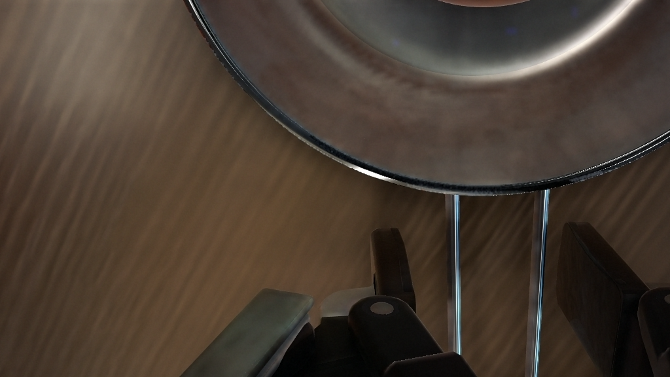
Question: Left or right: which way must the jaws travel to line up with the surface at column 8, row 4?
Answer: left

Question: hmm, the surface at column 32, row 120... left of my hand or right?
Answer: left

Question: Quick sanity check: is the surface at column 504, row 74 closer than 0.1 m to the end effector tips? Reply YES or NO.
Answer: YES

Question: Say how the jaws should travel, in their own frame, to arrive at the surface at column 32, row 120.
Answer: left by 0.113 m, then up by 0.032 m, then forward by 0.012 m

